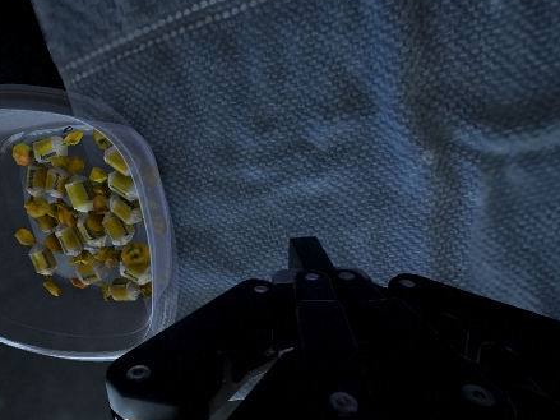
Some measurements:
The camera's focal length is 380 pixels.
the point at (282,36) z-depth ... 220mm
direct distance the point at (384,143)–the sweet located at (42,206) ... 233mm
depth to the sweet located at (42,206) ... 250mm
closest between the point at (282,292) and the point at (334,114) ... the point at (282,292)
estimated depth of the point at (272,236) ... 259mm
